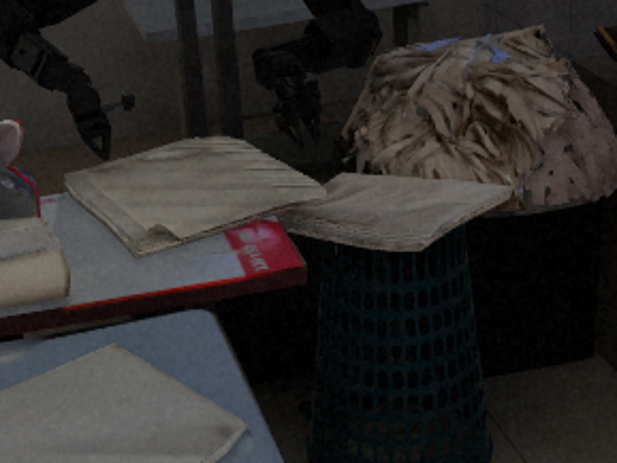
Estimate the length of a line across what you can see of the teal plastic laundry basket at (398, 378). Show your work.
Real size ≈ 41.6 cm
Edges: (314, 377), (479, 357)
Size in the image = sqrt((479 - 314)^2 + (377 - 357)^2) = 166 px
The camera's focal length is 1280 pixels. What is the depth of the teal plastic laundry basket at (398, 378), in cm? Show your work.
Depth = focal length * real size / size in the image = 1280 * 41.6 / 166 = 320.8 cm
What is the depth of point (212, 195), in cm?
266.8
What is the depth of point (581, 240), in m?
3.22
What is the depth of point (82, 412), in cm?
202.3
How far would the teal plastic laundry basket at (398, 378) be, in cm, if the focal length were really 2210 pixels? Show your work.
Depth = focal length * real size / size in the image = 2210 * 41.6 / 166 = 553.8 cm
